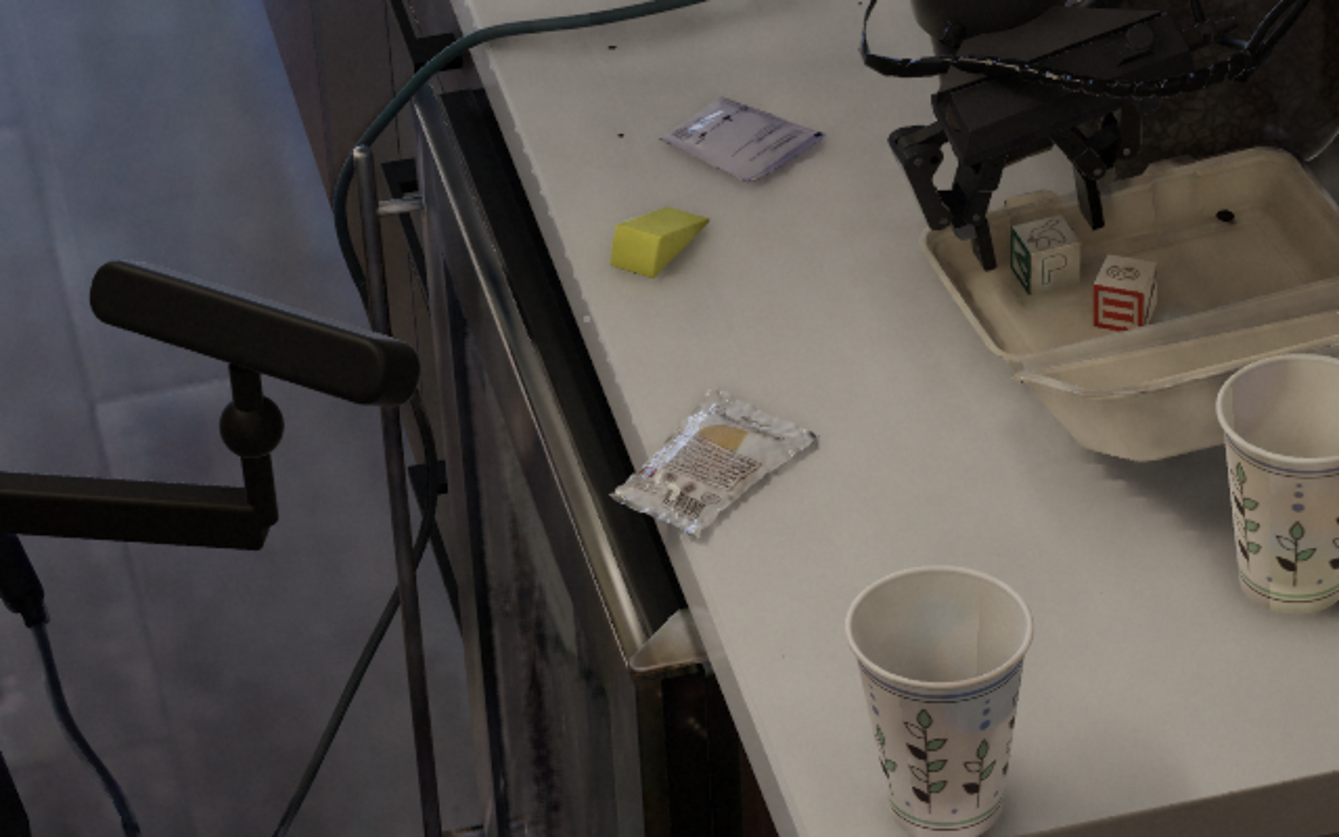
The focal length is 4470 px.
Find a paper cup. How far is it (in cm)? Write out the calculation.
Position in the image: (946, 708)
Edges: (866, 700), (1018, 700)
Span in pixels = 1018 - 866 = 152 px
True span ~ 7.3 cm
Depth = focal length * true span / span in pixels = 4470 * 7.3 / 152 = 214.7 cm
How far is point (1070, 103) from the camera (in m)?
2.347
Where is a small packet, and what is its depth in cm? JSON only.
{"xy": [743, 153], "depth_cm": 266.0}
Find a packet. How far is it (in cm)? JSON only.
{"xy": [735, 434], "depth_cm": 243.7}
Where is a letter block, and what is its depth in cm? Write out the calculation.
Position in the image: (1038, 268)
Edges: (1037, 220), (1054, 289)
Span in pixels = sqrt((1054 - 1037)**2 + (289 - 220)**2) = 71 px
True span ~ 4.1 cm
Depth = focal length * true span / span in pixels = 4470 * 4.1 / 71 = 258.1 cm
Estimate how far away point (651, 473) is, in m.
2.418
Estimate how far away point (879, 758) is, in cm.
217.7
